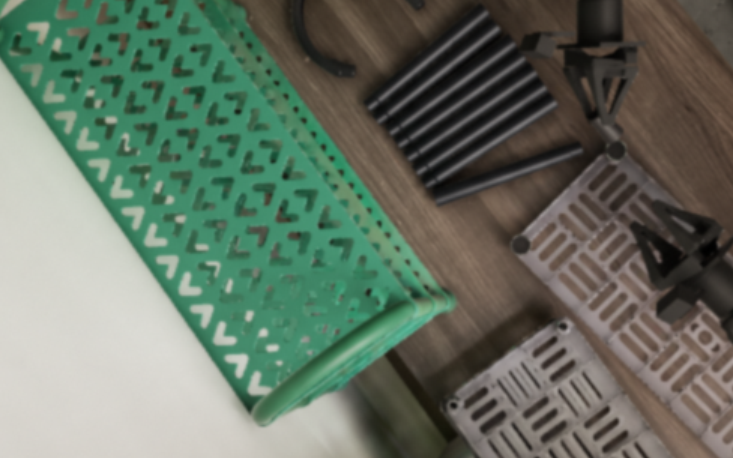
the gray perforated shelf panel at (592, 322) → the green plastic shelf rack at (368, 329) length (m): 0.6
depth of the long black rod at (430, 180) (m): 1.7
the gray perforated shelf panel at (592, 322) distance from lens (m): 1.7
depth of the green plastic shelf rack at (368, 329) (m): 1.2
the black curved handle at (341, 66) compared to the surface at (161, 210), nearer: surface at (161, 210)
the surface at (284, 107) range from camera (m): 1.5
